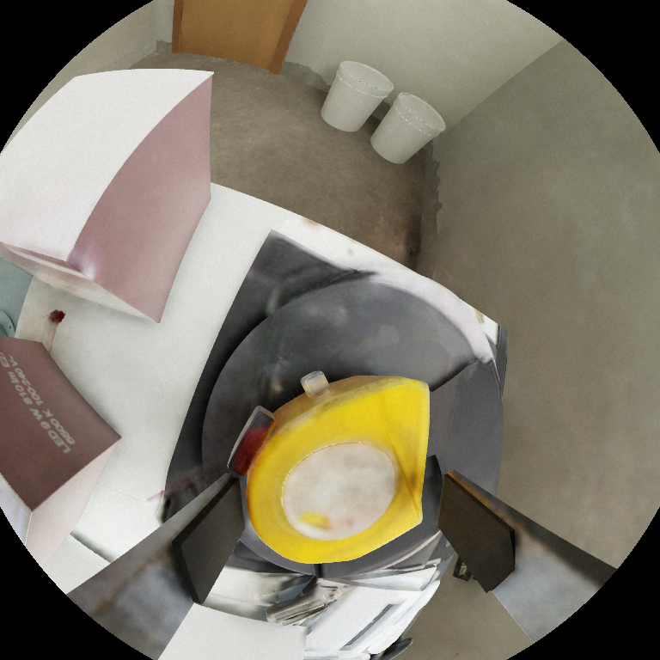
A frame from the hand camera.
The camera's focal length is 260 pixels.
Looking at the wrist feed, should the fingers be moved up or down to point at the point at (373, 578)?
That's a move down.

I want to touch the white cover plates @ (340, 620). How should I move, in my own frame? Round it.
It's 0.00 m right, 0.16 m down and 0.05 m forward.

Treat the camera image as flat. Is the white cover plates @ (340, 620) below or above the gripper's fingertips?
The white cover plates @ (340, 620) appears below the gripper's fingertips in the camera image.

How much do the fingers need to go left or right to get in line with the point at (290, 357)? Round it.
It's 0.03 m left.

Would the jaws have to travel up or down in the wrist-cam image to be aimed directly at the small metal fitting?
Shift down.

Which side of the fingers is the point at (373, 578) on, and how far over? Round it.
Just about 0.03 m right.

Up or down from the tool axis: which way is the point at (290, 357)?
To aim directly at the point at (290, 357), the end effector must shift, in its own frame, up.

